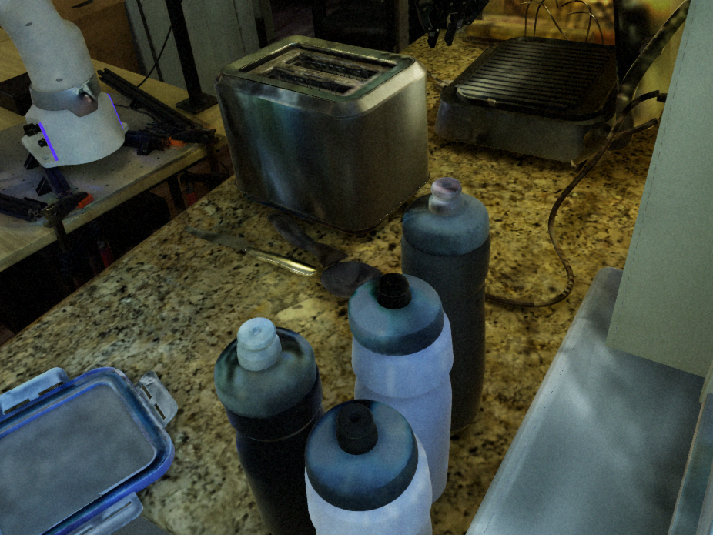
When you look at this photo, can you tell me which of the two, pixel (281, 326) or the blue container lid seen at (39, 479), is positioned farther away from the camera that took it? pixel (281, 326)
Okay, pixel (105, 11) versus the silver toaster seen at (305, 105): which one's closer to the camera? the silver toaster seen at (305, 105)
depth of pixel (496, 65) approx. 1.06 m
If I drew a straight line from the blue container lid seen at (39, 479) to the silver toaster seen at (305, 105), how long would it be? approx. 0.49 m
